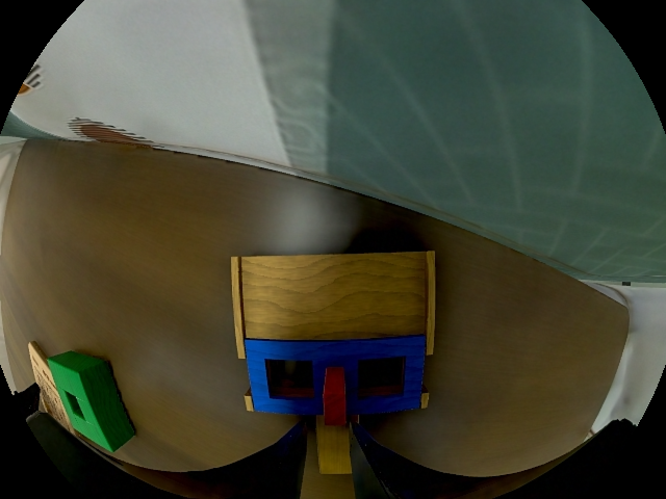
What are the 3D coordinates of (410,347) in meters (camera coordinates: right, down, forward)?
(0.035, 0.044, 0.099)

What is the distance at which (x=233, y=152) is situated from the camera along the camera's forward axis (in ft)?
0.414

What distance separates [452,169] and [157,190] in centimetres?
16.7

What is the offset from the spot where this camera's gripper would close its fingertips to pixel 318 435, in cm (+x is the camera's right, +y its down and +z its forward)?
(-0.4, 1.5, 0.4)

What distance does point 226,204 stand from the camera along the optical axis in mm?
126

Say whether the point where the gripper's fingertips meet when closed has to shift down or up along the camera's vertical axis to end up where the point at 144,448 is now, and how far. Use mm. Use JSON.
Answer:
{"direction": "down", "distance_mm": 102}

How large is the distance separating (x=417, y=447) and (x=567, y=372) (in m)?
0.142

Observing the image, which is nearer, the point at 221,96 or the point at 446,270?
the point at 221,96

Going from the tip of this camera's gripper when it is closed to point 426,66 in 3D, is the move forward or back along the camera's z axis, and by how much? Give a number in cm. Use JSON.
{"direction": "back", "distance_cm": 5.7}

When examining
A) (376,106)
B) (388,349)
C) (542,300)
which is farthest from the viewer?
(542,300)

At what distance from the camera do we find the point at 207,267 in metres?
0.125

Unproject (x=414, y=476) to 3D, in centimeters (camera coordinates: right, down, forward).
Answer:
(1.9, 5.2, 3.6)

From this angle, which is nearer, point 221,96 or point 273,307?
point 221,96

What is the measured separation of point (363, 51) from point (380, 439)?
0.596 feet

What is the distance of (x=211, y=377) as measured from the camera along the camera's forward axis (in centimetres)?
12.2

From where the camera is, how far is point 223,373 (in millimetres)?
122

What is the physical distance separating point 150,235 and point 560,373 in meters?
0.322

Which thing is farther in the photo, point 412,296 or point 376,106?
point 412,296

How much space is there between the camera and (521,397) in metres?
0.116

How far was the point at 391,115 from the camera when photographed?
61mm

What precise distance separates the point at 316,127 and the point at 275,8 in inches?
1.88

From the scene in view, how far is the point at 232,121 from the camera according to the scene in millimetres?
87

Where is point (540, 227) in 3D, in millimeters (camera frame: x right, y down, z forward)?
(98, -11, 85)

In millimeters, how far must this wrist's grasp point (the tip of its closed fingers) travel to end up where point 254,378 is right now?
40

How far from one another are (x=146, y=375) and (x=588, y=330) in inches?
14.00

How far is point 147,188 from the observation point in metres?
0.128

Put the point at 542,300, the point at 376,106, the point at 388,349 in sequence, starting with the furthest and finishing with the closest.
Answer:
the point at 542,300 > the point at 388,349 > the point at 376,106
